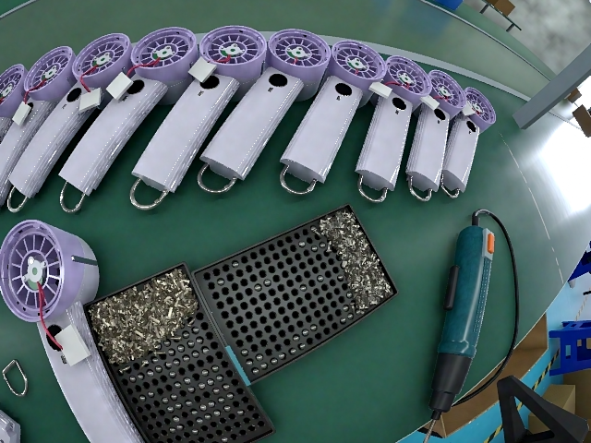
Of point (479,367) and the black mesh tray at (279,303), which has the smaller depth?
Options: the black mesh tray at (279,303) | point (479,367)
the black mesh tray at (279,303)
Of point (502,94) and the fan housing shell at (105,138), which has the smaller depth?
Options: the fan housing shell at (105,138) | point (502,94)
the fan housing shell at (105,138)
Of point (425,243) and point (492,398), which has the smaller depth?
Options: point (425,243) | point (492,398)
point (425,243)
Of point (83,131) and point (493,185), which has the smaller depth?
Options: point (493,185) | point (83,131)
point (83,131)
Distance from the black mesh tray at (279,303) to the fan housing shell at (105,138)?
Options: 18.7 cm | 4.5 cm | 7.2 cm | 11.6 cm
18.7 cm
